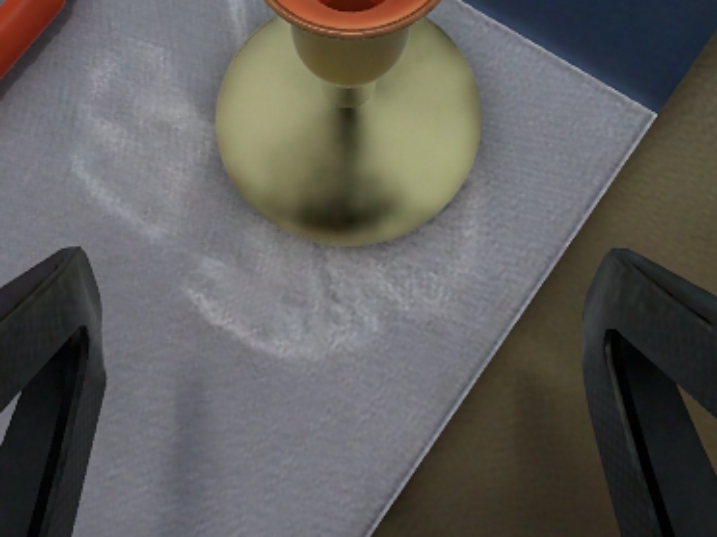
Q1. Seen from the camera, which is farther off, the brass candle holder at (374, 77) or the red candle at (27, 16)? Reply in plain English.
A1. The farther one is the red candle.

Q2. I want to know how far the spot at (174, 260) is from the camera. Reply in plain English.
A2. Estimated at 154 millimetres.

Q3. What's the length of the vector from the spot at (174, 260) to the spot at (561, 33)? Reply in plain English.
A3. Close to 122 millimetres.

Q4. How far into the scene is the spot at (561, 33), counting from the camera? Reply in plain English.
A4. I'd say 167 millimetres.

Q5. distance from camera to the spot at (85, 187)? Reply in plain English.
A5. I'd estimate 156 millimetres.

